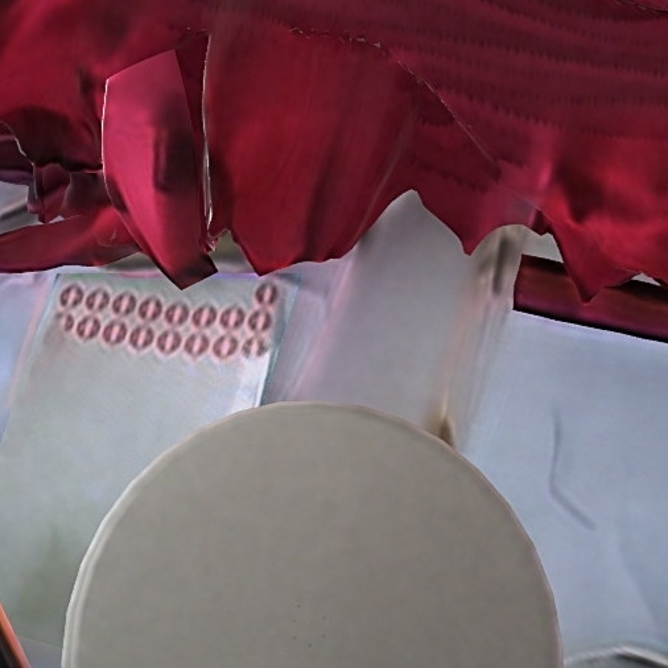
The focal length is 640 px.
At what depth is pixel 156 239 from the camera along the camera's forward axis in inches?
12.02

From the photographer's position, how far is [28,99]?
1.149ft

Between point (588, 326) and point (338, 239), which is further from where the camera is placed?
point (588, 326)

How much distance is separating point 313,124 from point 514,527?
289 millimetres

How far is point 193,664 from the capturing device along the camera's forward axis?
8.0cm

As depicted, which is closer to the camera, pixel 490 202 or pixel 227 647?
pixel 227 647

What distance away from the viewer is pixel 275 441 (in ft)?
0.310

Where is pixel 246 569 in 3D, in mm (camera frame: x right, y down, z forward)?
(-12, 32, 86)

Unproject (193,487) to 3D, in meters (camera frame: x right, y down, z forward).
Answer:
(-0.020, 0.022, 0.091)

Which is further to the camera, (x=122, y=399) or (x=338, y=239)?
(x=122, y=399)

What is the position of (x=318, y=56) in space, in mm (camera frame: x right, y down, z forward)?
(-10, -162, 388)

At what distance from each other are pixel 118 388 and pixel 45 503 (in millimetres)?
65

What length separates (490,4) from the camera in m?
0.425

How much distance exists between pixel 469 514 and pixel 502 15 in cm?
40.8

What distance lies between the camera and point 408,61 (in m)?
0.373

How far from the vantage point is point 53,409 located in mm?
313

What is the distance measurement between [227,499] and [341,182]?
23.8 centimetres

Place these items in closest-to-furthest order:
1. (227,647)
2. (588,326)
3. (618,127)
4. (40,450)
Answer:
(227,647)
(40,450)
(588,326)
(618,127)

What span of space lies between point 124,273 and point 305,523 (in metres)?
0.292

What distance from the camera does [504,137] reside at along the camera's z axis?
34.6cm

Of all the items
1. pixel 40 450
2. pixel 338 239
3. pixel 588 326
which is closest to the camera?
pixel 338 239

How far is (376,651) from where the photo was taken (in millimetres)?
81

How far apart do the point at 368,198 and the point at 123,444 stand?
6.54 inches
